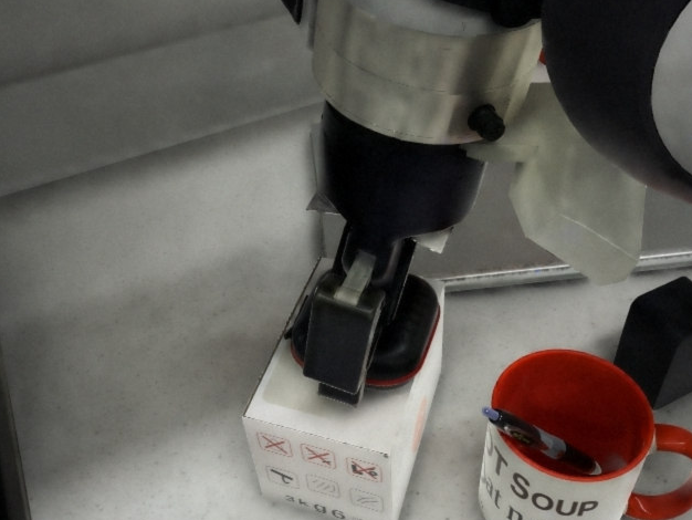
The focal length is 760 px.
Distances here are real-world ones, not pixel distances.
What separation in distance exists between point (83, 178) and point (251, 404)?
399 millimetres

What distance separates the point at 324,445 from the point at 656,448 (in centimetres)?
17.2

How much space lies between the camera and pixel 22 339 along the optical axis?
0.582 m

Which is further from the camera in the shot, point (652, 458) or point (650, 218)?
point (650, 218)

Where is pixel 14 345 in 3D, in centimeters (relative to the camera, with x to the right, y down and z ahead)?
(-25.2, 6.5, 57.7)

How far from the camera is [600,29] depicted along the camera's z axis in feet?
0.521

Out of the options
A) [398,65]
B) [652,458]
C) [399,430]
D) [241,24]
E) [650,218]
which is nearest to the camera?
[398,65]

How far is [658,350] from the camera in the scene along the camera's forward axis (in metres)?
0.476

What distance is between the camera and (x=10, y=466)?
49.4 centimetres

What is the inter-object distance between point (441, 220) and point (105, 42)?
479 mm

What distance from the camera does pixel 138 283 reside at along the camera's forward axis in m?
0.620

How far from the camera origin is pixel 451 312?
581 mm

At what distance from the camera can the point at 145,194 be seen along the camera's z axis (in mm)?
704

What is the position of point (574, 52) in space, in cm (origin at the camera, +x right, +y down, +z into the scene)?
(5.1, -4.6, 17.0)

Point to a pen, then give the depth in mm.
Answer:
(520,434), 380 mm

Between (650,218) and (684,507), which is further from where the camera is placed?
(650,218)

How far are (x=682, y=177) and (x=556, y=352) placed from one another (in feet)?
0.893

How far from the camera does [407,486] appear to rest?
18.70 inches
